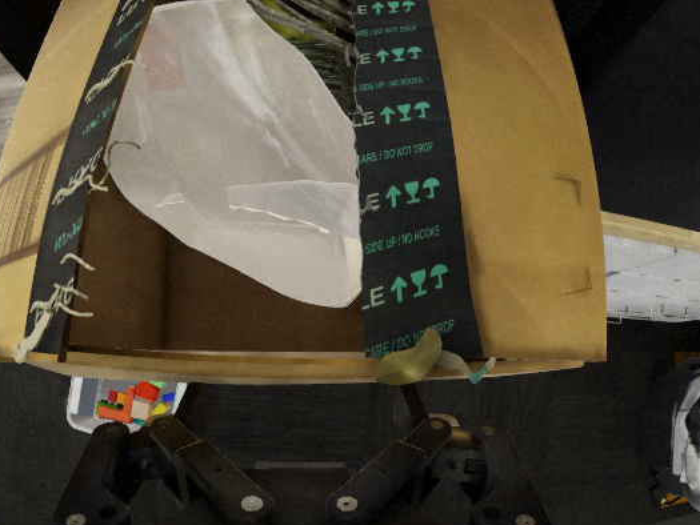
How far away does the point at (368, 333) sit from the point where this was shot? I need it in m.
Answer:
I'd say 0.134 m.
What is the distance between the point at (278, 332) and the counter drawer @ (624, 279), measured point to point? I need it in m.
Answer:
0.672 m or so.
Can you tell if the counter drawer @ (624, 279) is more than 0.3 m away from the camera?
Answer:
Yep.
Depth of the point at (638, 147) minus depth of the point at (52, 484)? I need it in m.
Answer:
Depth difference is -0.763 m.
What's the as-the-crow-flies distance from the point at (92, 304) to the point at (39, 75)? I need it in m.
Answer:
~0.137 m
